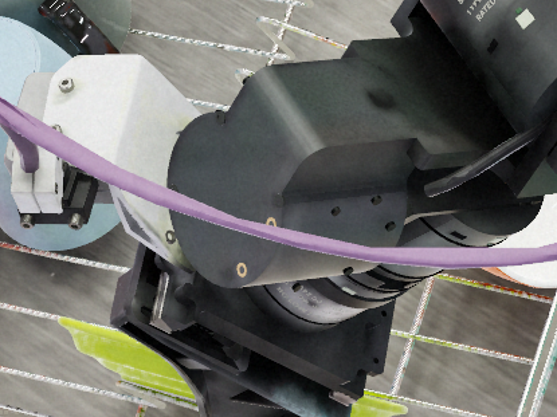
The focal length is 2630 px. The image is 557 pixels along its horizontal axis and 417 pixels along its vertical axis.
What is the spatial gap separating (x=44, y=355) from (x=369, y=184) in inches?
16.84

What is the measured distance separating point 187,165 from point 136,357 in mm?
228

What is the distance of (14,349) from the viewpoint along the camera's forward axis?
1.228 meters

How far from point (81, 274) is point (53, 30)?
119 millimetres

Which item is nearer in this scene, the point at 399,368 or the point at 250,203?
the point at 250,203

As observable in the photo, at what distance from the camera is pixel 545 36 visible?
0.807m

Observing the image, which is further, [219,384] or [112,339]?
[112,339]

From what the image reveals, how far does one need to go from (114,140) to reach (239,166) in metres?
0.090

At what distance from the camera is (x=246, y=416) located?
100.3 centimetres

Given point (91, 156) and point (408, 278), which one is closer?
point (91, 156)

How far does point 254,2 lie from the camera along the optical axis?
1.281 metres

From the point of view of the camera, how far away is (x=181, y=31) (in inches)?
50.52

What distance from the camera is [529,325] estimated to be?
46.16 inches

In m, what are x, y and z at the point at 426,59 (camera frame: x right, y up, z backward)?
(0.048, 0.048, -0.851)

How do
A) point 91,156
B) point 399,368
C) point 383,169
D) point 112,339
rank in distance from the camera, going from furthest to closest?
1. point 399,368
2. point 112,339
3. point 383,169
4. point 91,156

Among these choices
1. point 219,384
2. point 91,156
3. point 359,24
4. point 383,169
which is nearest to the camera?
point 91,156

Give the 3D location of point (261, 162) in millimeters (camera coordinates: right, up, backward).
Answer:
(-5, 14, -809)

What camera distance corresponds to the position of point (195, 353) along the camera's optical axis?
0.930 m

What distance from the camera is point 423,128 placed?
2.703 feet

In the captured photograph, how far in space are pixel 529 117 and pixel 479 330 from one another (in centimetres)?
37.4

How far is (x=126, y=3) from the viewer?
4.106 feet

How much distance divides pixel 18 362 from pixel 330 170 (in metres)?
0.447

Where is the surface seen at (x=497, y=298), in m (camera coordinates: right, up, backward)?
(0.098, -0.040, -1.182)
